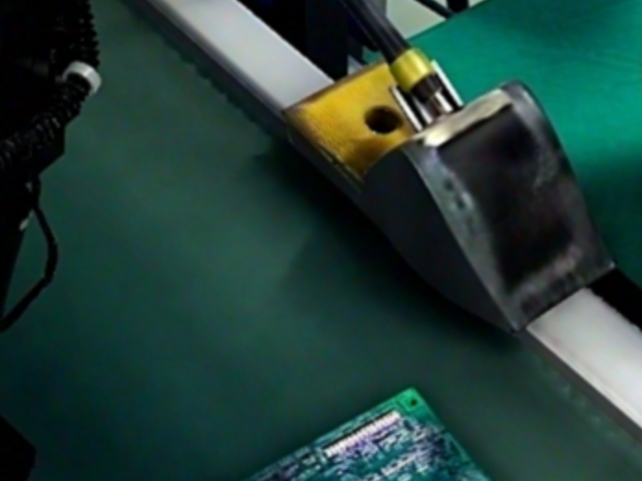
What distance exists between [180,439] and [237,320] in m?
0.08

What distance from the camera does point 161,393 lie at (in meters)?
0.73

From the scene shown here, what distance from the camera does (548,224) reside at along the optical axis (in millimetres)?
743

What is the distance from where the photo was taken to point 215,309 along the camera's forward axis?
76.6 centimetres

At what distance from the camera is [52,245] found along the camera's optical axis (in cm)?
61.2

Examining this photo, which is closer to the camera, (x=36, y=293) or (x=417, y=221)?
(x=36, y=293)

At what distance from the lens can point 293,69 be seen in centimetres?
86.5

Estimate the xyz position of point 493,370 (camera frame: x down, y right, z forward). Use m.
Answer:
(0.065, 0.086, 0.739)

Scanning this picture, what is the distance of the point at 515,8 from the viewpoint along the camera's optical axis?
35.87 inches

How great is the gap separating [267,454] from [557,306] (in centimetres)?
16.6

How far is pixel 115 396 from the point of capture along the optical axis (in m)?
0.73

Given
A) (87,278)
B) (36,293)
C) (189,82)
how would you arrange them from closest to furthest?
(36,293) → (87,278) → (189,82)

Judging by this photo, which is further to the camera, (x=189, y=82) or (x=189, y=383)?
(x=189, y=82)

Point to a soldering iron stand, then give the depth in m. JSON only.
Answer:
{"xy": [472, 174], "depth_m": 0.724}

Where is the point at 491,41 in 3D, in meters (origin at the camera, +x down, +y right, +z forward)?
(-0.121, 0.103, 0.891)

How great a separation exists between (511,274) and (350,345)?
89mm

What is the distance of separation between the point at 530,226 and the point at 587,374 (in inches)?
3.08

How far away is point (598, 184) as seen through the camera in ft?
2.66
